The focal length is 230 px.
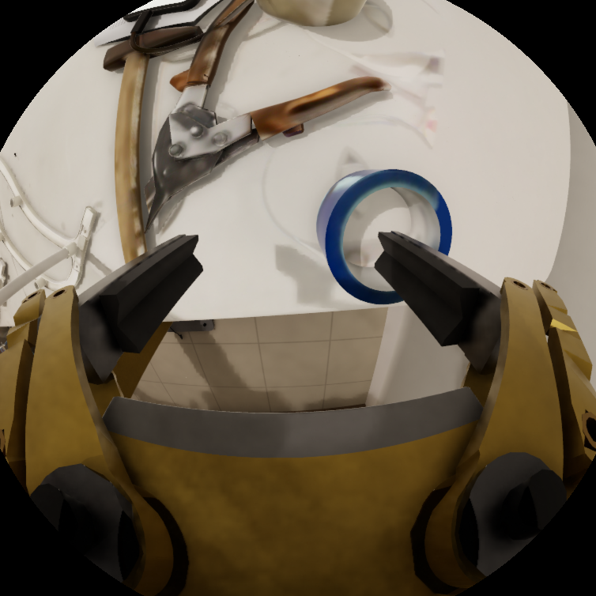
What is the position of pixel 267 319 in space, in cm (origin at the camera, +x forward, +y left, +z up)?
(114.0, 15.2, -10.8)

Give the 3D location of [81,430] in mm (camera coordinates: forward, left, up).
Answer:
(11, 19, -12)

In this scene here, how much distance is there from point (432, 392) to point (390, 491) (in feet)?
2.991

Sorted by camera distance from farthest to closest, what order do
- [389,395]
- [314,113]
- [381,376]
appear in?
1. [381,376]
2. [389,395]
3. [314,113]

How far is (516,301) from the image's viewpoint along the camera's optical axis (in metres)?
0.032

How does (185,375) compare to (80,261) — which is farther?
(185,375)

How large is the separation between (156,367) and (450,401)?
1.670m

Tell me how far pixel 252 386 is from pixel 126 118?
4.871ft

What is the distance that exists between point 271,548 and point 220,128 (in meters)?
0.195

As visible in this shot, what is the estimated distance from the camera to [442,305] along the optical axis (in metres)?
0.065

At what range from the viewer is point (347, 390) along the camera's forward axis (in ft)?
4.828

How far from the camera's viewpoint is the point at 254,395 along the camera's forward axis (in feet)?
4.770

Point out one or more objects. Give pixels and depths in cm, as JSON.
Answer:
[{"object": "hammer", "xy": [132, 239], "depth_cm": 16.4}, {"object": "blue tape roll", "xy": [330, 228], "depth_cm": 14.4}, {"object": "white pole", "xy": [62, 254], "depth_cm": 14.9}]

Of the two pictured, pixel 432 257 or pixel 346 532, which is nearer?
pixel 346 532

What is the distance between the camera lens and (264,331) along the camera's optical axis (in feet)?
3.860

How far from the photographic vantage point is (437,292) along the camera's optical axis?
0.223 ft

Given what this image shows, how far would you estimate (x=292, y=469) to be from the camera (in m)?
0.016

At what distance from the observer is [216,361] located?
1.277m
